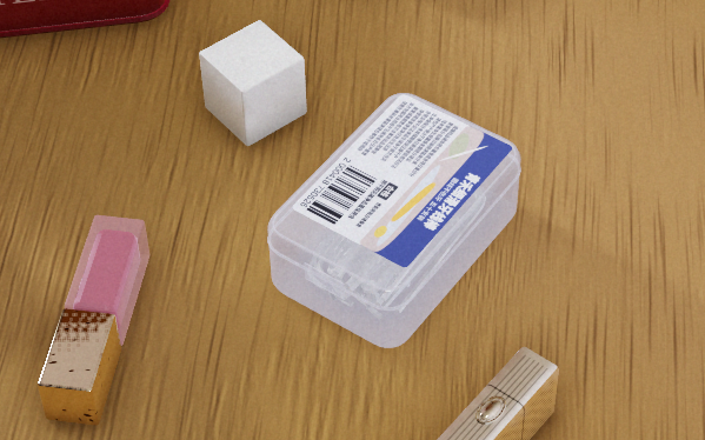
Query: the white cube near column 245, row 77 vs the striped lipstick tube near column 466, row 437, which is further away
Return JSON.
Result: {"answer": "white cube"}
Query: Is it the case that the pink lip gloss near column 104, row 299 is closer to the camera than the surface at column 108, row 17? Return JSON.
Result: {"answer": true}
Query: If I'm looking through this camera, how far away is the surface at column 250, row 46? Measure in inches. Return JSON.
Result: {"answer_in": 28.0}
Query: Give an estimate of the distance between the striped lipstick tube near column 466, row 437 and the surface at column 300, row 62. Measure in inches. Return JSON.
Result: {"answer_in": 7.5}
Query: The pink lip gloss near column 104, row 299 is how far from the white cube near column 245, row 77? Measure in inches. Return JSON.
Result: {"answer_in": 4.5}
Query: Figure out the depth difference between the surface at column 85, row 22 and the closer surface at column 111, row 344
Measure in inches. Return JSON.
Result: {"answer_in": 5.2}
